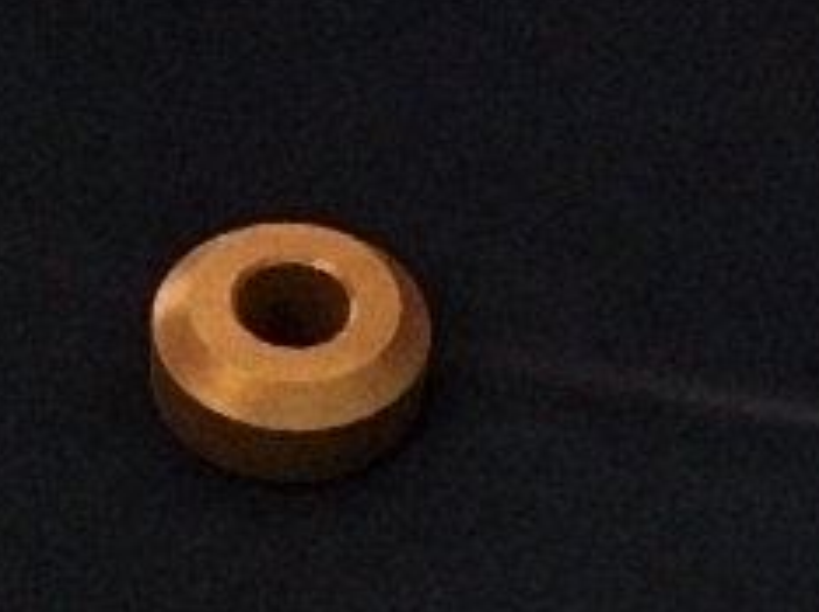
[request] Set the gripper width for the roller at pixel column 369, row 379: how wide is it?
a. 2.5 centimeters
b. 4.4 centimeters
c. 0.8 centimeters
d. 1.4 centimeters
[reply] a
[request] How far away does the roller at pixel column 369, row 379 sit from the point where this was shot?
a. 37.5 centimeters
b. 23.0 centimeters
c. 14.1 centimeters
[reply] b
